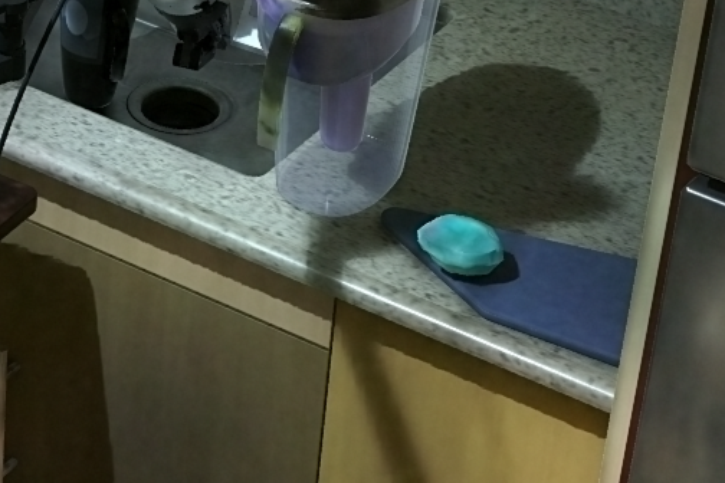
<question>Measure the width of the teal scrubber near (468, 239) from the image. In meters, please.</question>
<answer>Maybe 0.07 m.</answer>
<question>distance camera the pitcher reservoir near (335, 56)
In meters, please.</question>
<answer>Looks like 2.50 m.</answer>
